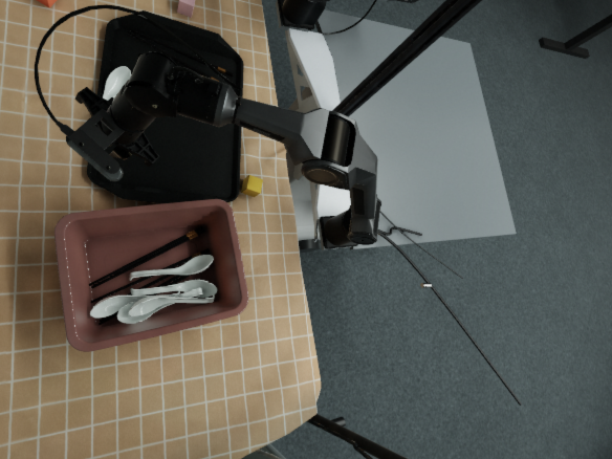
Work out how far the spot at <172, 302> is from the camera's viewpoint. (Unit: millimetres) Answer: about 703mm
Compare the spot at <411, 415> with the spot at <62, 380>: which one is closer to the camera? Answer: the spot at <62, 380>
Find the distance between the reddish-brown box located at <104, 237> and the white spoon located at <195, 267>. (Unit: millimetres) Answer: about 179mm
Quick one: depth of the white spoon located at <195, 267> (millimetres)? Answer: about 740mm
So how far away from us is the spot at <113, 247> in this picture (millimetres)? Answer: about 692mm
